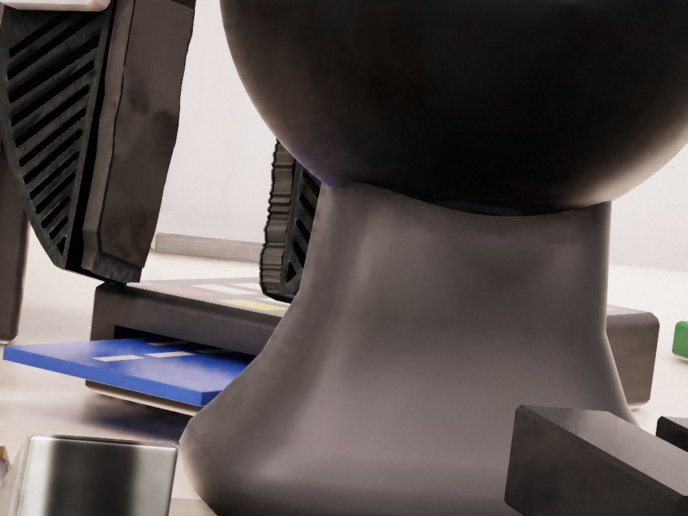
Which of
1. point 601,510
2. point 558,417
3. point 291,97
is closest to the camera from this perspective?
point 601,510

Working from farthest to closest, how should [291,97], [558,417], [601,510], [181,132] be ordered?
[181,132], [291,97], [558,417], [601,510]

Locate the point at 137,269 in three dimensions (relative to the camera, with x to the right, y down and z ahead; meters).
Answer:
(-0.047, 0.003, 0.514)

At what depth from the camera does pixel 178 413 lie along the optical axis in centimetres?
51.5

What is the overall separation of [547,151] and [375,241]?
37mm

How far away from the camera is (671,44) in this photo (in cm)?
38.1

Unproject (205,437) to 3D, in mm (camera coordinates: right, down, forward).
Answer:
(-25, 33, 415)

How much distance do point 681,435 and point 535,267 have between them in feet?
0.21

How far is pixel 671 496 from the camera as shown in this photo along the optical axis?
0.29m

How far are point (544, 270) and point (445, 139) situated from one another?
0.04 meters

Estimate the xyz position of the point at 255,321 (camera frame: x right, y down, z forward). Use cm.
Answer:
(-1.9, 1.4, 49.9)

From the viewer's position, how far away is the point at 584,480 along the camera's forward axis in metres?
0.33

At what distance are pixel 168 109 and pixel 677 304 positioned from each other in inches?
17.53

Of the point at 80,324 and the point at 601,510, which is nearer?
the point at 601,510

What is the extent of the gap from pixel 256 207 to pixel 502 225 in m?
0.63

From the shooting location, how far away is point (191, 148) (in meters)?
1.02

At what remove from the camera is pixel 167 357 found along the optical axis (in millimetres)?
499

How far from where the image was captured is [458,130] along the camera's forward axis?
15.02 inches

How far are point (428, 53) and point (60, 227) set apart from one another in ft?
0.51

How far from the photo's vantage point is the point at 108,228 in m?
0.50

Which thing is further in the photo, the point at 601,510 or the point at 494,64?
the point at 494,64

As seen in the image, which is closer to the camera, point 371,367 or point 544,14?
point 544,14

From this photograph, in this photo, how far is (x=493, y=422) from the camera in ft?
1.32
